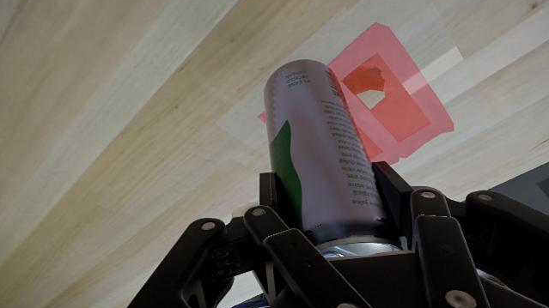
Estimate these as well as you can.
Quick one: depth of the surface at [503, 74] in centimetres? approximately 28.4 cm
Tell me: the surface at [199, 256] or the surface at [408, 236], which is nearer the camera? the surface at [199, 256]
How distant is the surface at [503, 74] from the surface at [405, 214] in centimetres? approximately 23.6 cm
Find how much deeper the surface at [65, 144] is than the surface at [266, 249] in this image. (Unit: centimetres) approximately 20.1 cm
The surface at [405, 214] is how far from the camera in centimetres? approximately 13.0 cm
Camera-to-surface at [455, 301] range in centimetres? approximately 6.9 cm
